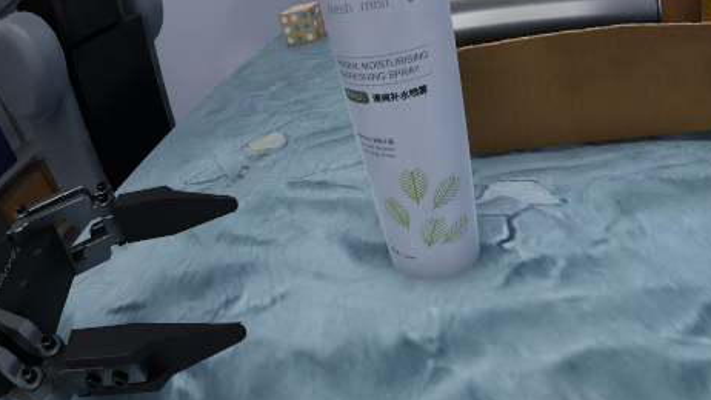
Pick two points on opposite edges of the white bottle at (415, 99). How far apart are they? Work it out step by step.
True size ≈ 4.2 cm
Opposite edges: (349, 114), (461, 89)
Apparent size = √((461 − 349)² + (114 − 89)²) = 115 px
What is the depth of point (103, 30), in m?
0.432
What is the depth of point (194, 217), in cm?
17.2
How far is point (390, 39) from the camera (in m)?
0.122
